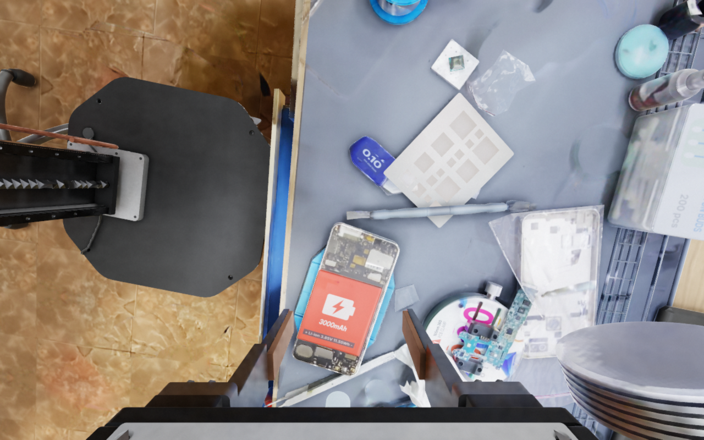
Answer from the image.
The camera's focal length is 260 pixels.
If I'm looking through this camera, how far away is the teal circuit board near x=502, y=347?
~0.261 m.
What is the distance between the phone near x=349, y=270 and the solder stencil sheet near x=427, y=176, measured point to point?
~0.121 m.
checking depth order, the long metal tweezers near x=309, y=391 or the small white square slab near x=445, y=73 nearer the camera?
The small white square slab.
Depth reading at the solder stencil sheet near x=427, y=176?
~0.258 m.
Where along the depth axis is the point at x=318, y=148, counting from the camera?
~0.261 m.
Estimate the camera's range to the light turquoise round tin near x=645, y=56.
~0.243 m.
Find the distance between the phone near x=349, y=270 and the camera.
~0.261 m.
